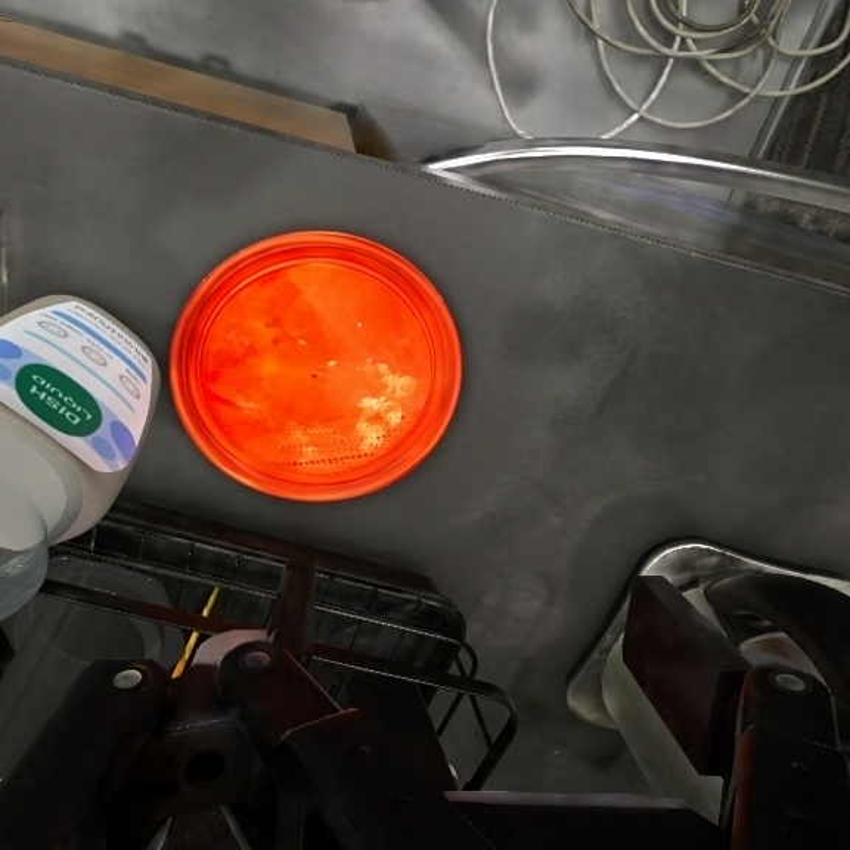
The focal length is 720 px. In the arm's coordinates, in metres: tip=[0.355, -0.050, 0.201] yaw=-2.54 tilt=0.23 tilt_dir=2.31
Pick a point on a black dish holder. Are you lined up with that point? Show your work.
Black dish holder: at (186, 530)
Going straight down, the gripper lands at: (389, 290)
Offset right in the picture ~ -0.105 m
Offset up in the picture ~ -0.126 m
Picture right, in the arm's axes = (cos(yaw), sin(yaw)) = (cos(-2.54), sin(-2.54)) = (-0.824, -0.566)
Picture up, in the arm's axes = (-sin(yaw), cos(yaw)) = (0.566, -0.824)
Move = offset right * picture right + offset up * picture up = -0.105 * (-0.824, -0.566) + (-0.126) * (0.566, -0.824) = (0.015, 0.163) m
New position = tip + move = (0.355, -0.050) + (0.015, 0.163) = (0.370, 0.113) m
Length of the move = sqrt(0.015**2 + 0.163**2) = 0.164 m
Lined up (within 0.02 m)? 0.164 >= 0.02, so no
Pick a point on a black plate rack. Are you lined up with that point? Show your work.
Black plate rack: at (344, 660)
Going straight down, the gripper lands at: (389, 290)
Offset right in the picture ~ -0.019 m
Offset up in the picture ~ -0.142 m
Picture right, in the arm's axes = (cos(yaw), sin(yaw)) = (cos(-2.54), sin(-2.54)) = (-0.824, -0.566)
Picture up, in the arm's axes = (-sin(yaw), cos(yaw)) = (0.566, -0.824)
Move = offset right * picture right + offset up * picture up = -0.019 * (-0.824, -0.566) + (-0.142) * (0.566, -0.824) = (-0.065, 0.128) m
New position = tip + move = (0.355, -0.050) + (-0.065, 0.128) = (0.290, 0.078) m
Length of the move = sqrt((-0.065)**2 + 0.128**2) = 0.144 m
Lined up (within 0.02 m)? 0.144 >= 0.02, so no
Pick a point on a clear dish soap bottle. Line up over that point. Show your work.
Clear dish soap bottle: at (43, 477)
Going straight down, the gripper lands at: (389, 290)
Offset right in the picture ~ -0.133 m
Offset up in the picture ~ -0.033 m
Picture right, in the arm's axes = (cos(yaw), sin(yaw)) = (cos(-2.54), sin(-2.54)) = (-0.824, -0.566)
Picture up, in the arm's axes = (-sin(yaw), cos(yaw)) = (0.566, -0.824)
Move = offset right * picture right + offset up * picture up = -0.133 * (-0.824, -0.566) + (-0.033) * (0.566, -0.824) = (0.091, 0.102) m
New position = tip + move = (0.355, -0.050) + (0.091, 0.102) = (0.446, 0.052) m
Length of the move = sqrt(0.091**2 + 0.102**2) = 0.137 m
Lined up before the move (within 0.02 m)? 0.137 >= 0.02, so no
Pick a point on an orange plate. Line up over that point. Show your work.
Orange plate: at (270, 347)
Going straight down, the gripper lands at: (389, 290)
Offset right in the picture ~ -0.063 m
Offset up in the picture ~ -0.035 m
Picture right, in the arm's axes = (cos(yaw), sin(yaw)) = (cos(-2.54), sin(-2.54)) = (-0.824, -0.566)
Picture up, in the arm's axes = (-sin(yaw), cos(yaw)) = (0.566, -0.824)
Move = offset right * picture right + offset up * picture up = -0.063 * (-0.824, -0.566) + (-0.035) * (0.566, -0.824) = (0.032, 0.064) m
New position = tip + move = (0.355, -0.050) + (0.032, 0.064) = (0.387, 0.014) m
Length of the move = sqrt(0.032**2 + 0.064**2) = 0.072 m
Lined up before the move (within 0.02 m)? 0.072 >= 0.02, so no
